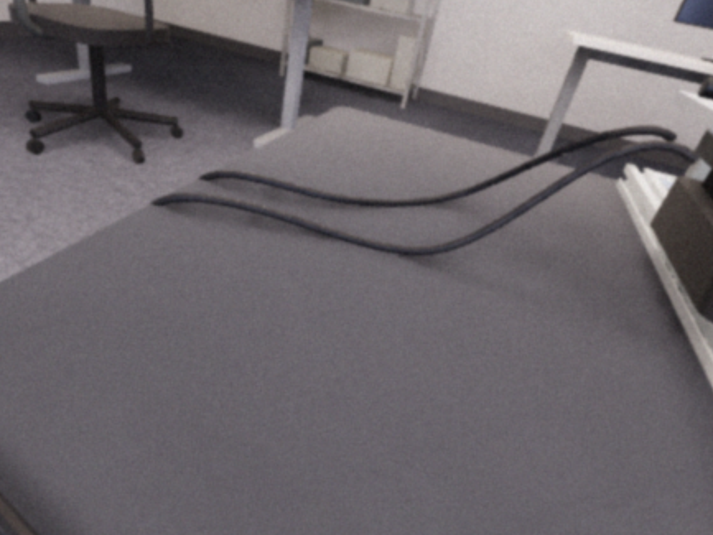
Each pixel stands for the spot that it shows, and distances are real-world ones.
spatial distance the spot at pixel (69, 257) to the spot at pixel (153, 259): 3.0 cm
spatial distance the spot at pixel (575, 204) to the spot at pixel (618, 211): 3.3 cm
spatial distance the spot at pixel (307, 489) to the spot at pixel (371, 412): 3.3 cm
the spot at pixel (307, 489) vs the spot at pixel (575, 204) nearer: The spot at pixel (307, 489)
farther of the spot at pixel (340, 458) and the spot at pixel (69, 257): The spot at pixel (69, 257)
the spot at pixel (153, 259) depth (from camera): 19.2 cm
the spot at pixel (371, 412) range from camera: 14.8 cm
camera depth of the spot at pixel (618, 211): 35.0 cm
